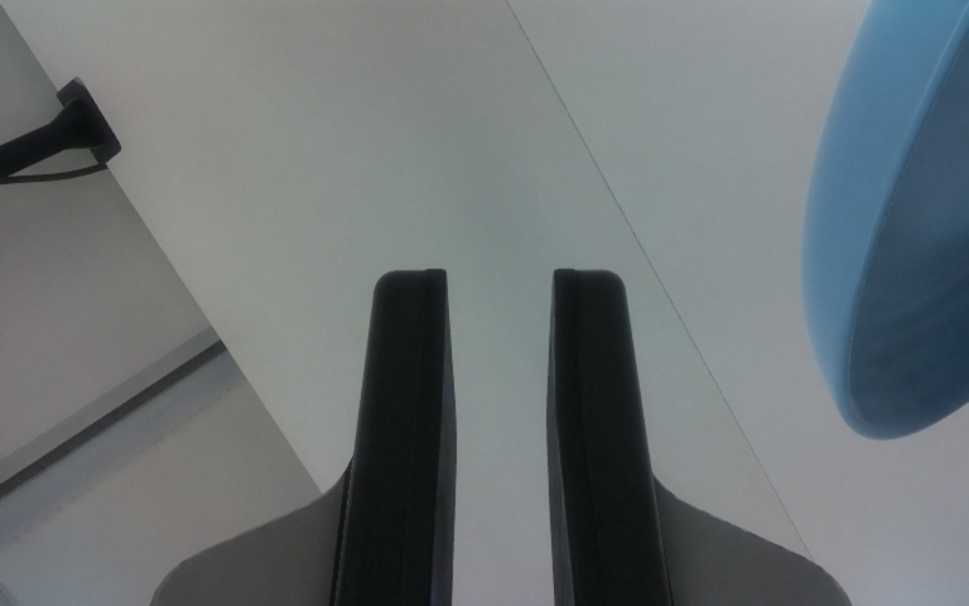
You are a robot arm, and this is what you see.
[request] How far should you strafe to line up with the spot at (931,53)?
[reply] right: 62mm
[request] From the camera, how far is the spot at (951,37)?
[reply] 133mm
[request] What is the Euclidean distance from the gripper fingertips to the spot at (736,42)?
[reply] 397mm
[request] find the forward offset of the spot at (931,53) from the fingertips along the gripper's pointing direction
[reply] 59mm
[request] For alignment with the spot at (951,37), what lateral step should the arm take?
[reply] right: 63mm
